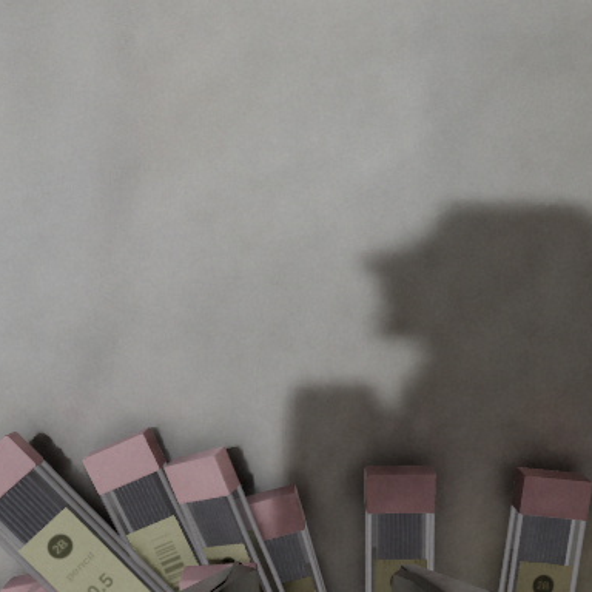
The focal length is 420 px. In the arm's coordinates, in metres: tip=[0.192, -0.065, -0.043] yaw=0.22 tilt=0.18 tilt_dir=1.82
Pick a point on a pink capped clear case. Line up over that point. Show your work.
Pink capped clear case: at (50, 524)
Going straight down, the gripper lands at: (319, 479)
Gap right in the image ≈ -0.068 m
Gap up in the image ≈ -0.005 m
Image right, in the arm's axes = (cos(yaw), sin(yaw)) = (cos(0.22), sin(0.22)) = (0.976, 0.218)
Image up, in the arm's axes = (-sin(yaw), cos(yaw)) = (-0.218, 0.976)
Move = gap right × image right + gap up × image up = -0.068 × (0.976, 0.218) + (-0.005) × (-0.218, 0.976) = (-0.065, -0.020) m
New position = tip + move = (0.192, -0.065) + (-0.065, -0.020) = (0.127, -0.085) m
Distance to move = √((-0.065)² + (-0.020)²) = 0.068 m
Lined up already (within 0.02 m)? 0.068 ≥ 0.02, so no
